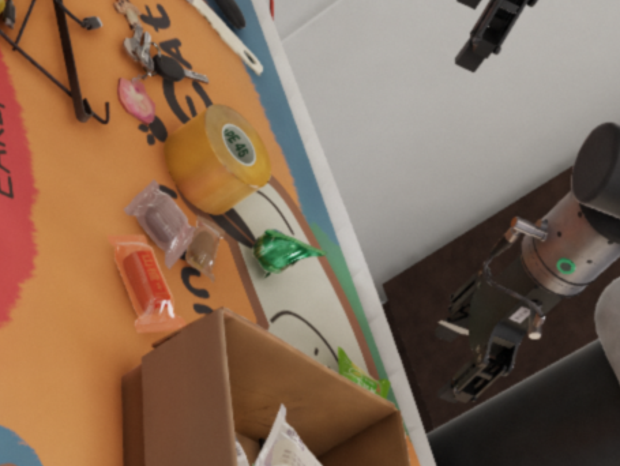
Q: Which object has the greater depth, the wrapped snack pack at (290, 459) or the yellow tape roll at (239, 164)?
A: the yellow tape roll
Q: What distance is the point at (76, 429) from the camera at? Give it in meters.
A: about 1.24 metres
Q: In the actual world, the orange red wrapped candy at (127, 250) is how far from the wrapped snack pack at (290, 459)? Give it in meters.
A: about 0.21 metres
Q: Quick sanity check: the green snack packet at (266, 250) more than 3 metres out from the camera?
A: nope
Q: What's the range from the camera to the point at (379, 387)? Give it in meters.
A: about 1.52 metres
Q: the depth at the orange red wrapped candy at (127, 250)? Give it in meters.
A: about 1.35 metres
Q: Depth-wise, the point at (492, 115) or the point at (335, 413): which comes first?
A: the point at (335, 413)
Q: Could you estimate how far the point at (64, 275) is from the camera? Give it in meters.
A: about 1.31 metres
